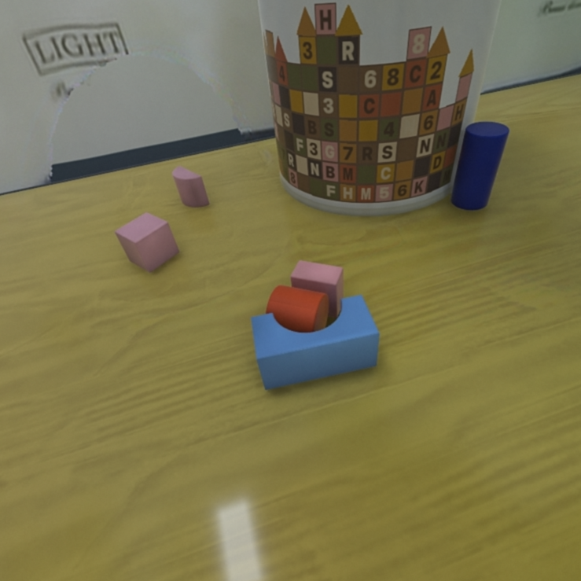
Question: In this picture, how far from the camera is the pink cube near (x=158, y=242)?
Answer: 273 mm.

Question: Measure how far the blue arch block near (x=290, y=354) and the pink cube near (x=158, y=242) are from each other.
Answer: 151 mm.

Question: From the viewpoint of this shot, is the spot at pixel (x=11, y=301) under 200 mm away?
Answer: Nope.

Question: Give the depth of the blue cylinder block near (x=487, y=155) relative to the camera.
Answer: 259 mm.

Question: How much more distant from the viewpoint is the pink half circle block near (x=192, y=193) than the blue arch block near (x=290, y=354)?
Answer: 152 mm.

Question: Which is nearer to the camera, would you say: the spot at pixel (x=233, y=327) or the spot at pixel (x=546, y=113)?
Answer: The spot at pixel (x=233, y=327).

